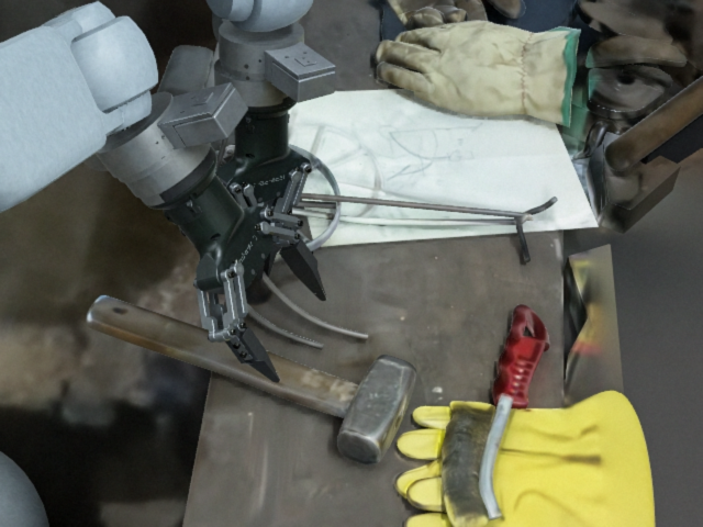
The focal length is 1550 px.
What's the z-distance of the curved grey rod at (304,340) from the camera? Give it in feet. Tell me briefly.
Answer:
Maybe 4.8 ft.
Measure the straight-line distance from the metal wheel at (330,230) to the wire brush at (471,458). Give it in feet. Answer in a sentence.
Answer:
It comes to 1.0 ft.
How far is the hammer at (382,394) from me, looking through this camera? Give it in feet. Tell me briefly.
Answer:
About 4.5 ft from the camera.
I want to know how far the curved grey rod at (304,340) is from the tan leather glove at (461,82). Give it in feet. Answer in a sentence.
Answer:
That's roughly 1.3 ft.
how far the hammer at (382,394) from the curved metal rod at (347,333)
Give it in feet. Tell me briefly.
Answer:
Around 0.3 ft.
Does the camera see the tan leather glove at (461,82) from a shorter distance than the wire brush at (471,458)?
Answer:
No.
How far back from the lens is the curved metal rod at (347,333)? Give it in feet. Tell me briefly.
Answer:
Roughly 4.8 ft.
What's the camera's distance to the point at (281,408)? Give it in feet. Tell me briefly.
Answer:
About 4.6 ft from the camera.
